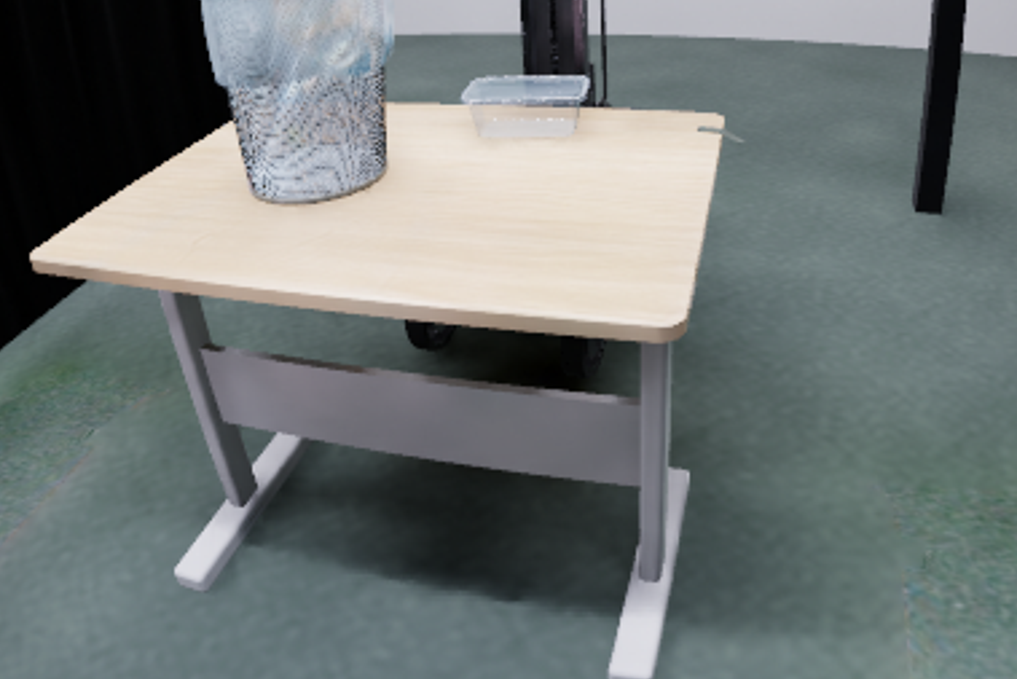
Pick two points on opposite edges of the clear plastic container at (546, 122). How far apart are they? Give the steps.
True size ≈ 14.4 cm
Opposite edges: (472, 119), (576, 119)
Size in pixels = 576 - 472 = 104 px
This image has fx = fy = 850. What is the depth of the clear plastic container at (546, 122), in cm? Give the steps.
Depth = focal length · true size / size in pixels = 850 · 14.4 / 104 = 117.7 cm
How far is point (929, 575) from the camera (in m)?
1.158
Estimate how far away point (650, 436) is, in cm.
103.0
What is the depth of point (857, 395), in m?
1.587
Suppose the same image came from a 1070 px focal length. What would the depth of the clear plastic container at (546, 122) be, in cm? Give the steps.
Depth = focal length · true size / size in pixels = 1070 · 14.4 / 104 = 148.2 cm
